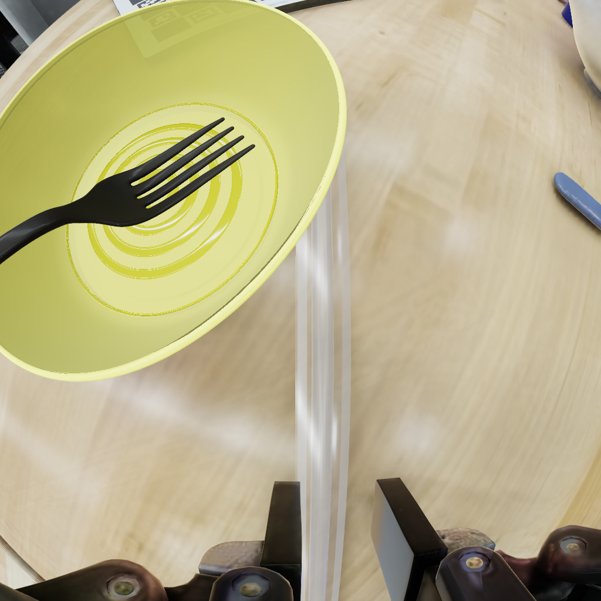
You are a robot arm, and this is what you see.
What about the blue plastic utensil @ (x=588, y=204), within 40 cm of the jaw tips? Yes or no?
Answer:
yes
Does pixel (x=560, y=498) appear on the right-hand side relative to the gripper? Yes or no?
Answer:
yes
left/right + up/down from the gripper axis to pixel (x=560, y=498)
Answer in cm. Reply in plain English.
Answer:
The alignment correction needed for pixel (x=560, y=498) in the gripper's frame is 11.4 cm right and 3.2 cm down.
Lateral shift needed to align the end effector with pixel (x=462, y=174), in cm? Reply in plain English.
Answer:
The lateral shift required before the jaws line up with pixel (x=462, y=174) is 5.5 cm right.
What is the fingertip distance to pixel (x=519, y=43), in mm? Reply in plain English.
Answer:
The distance from the fingertips to pixel (x=519, y=43) is 290 mm.
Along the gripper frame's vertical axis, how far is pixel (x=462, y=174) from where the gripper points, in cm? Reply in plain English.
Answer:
In gripper coordinates, the vertical correction needed to align with pixel (x=462, y=174) is 11.4 cm up.
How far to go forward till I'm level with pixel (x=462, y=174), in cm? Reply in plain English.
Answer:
Along where the gripper points, the separation between its tips and pixel (x=462, y=174) is 1.7 cm.
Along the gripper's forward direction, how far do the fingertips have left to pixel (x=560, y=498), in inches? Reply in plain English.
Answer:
Ignoring sideways offset, pixel (x=560, y=498) is ahead of the fingertips along the approach axis by 0.6 in.
